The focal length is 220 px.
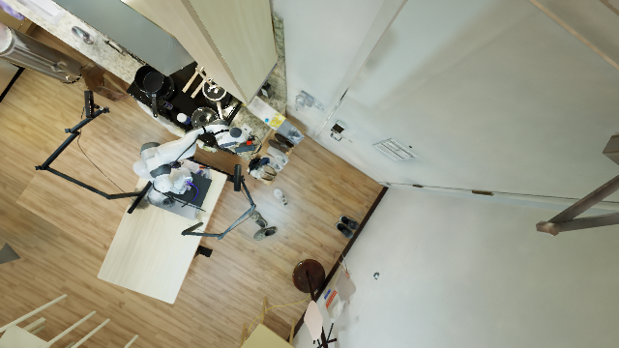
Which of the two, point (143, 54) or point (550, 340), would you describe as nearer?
point (550, 340)

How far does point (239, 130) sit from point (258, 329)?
202.8cm

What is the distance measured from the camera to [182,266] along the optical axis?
74.31 inches

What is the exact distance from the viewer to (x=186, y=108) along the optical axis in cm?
173.9

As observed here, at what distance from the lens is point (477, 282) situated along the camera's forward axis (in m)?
1.11

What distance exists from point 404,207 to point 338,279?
1084 millimetres

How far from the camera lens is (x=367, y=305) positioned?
5.764 feet

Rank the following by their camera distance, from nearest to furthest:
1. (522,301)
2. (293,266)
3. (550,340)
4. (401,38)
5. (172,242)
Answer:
(401,38), (550,340), (522,301), (172,242), (293,266)

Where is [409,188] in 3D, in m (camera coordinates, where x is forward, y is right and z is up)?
(2.163, 0.981, -0.147)

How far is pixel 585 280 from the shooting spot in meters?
0.78

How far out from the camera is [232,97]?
1786mm

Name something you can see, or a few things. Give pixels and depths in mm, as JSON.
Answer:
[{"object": "blue-grey package", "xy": [295, 133], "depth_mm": 2106}, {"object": "black saucepan", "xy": [159, 86], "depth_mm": 1708}, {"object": "white plastic bag", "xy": [260, 105], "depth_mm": 1782}, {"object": "cabinet door", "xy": [190, 21], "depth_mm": 579}]

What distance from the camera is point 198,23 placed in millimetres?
576

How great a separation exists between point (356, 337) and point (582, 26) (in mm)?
1954

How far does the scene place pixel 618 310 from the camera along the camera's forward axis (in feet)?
2.24

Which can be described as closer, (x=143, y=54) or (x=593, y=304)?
(x=593, y=304)

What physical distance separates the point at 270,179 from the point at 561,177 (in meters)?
1.93

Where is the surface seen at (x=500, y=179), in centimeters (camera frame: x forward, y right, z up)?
(101.3, 87.6, -2.4)
